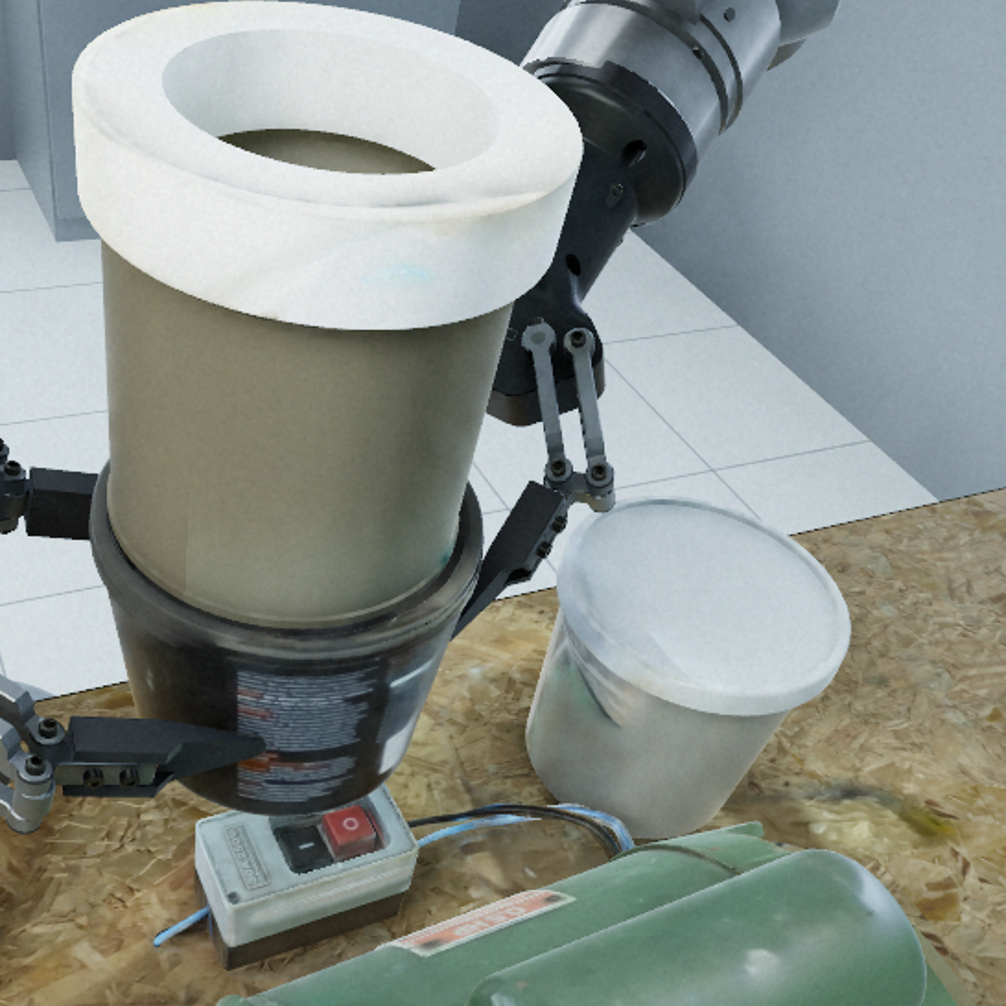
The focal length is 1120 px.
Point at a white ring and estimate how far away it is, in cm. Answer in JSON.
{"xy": [398, 244], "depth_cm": 21.9}
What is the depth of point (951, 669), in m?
0.651
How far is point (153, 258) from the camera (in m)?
0.232
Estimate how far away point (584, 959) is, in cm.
24.6
